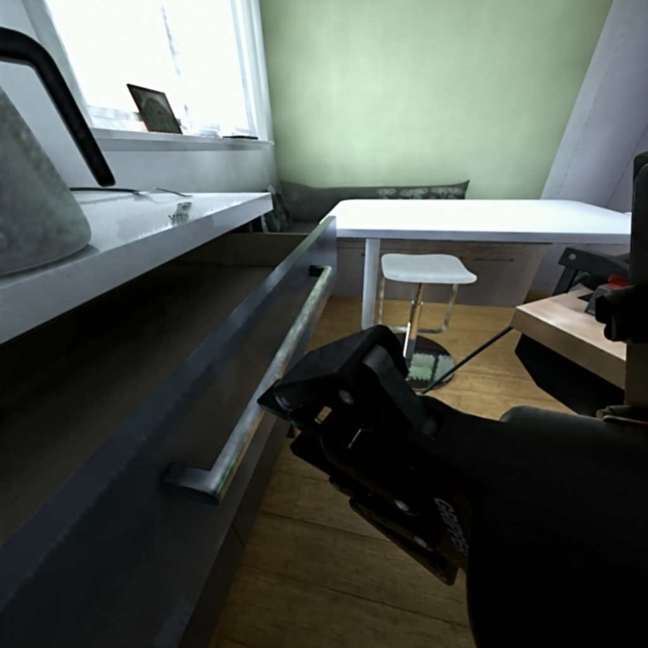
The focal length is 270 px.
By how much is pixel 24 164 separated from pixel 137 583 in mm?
308

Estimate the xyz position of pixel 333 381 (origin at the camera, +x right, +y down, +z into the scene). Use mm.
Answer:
(3, 17, 79)

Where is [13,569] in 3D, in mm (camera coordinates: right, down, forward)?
(-107, 85, 92)

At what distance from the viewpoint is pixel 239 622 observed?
676 millimetres

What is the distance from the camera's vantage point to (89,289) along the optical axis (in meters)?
0.256

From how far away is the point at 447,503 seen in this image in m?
0.084

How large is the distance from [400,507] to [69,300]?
0.307m

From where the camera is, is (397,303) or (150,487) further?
(397,303)

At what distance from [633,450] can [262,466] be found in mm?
864

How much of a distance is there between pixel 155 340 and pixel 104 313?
16.5 centimetres

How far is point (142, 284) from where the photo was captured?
58.8cm

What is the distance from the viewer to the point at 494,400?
1241 millimetres

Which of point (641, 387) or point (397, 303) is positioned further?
point (397, 303)

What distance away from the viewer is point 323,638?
0.649 meters

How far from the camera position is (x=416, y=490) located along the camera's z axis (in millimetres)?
92

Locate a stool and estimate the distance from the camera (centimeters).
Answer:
[419,354], 151.3 centimeters

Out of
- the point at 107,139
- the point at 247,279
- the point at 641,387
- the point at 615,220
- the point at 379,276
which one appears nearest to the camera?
the point at 641,387

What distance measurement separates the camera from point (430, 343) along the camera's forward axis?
1594mm
